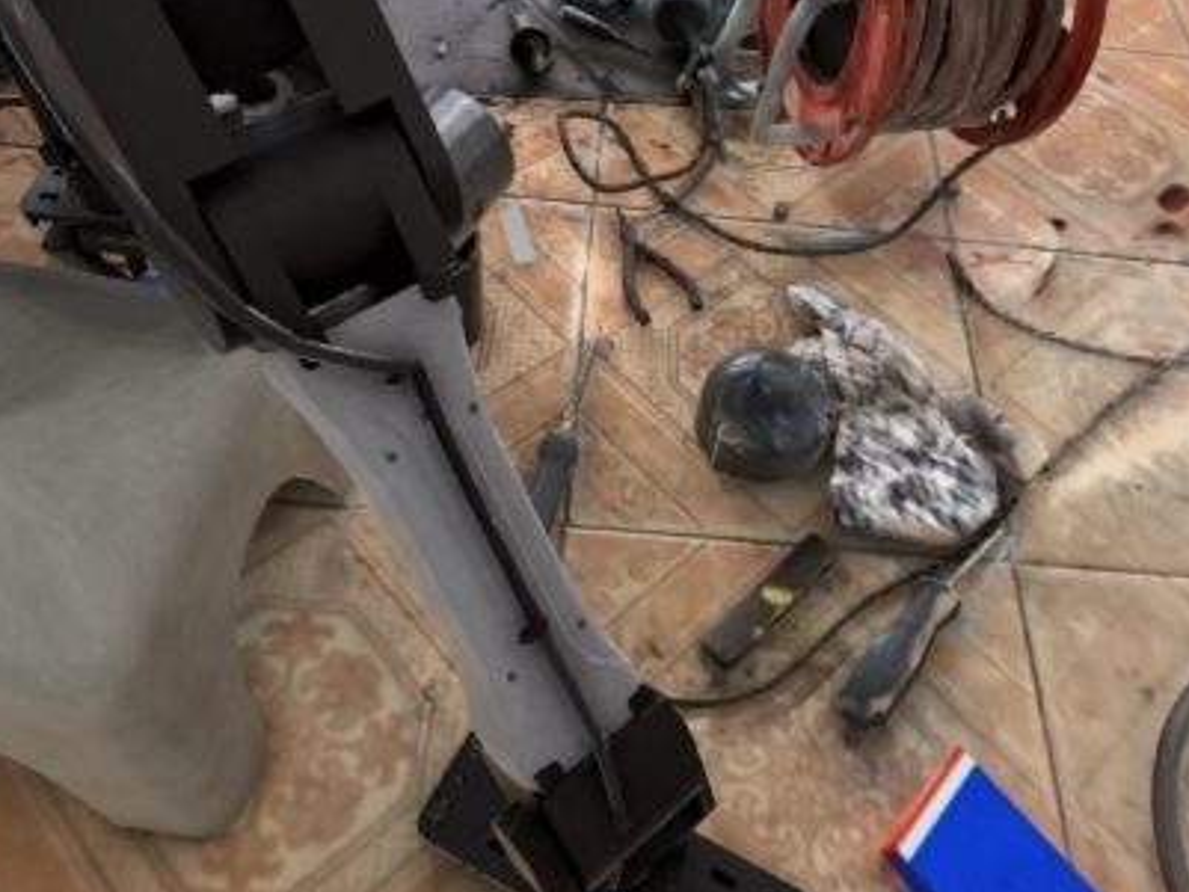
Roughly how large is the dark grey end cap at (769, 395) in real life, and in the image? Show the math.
True size ≈ 9.0 cm
Edges: (749, 479), (781, 350)
Size in the image = √((781 − 749)² + (479 − 350)²) = 133 px
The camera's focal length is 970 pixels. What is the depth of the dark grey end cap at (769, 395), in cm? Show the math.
Depth = focal length × true size / size in the image = 970 × 9.0 / 133 = 65.6 cm
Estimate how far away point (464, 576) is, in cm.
34.7
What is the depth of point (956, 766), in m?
0.546
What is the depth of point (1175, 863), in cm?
53.8
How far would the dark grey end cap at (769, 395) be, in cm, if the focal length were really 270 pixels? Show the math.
Depth = focal length × true size / size in the image = 270 × 9.0 / 133 = 18.3 cm
